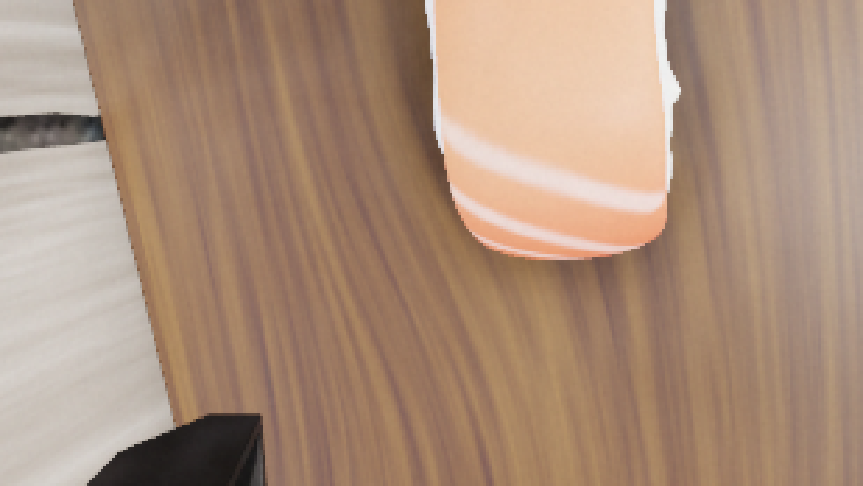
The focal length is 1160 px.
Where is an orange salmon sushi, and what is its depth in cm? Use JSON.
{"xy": [587, 118], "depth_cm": 15.1}
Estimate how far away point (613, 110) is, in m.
0.151
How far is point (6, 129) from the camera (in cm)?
15.9
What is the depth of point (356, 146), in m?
0.181
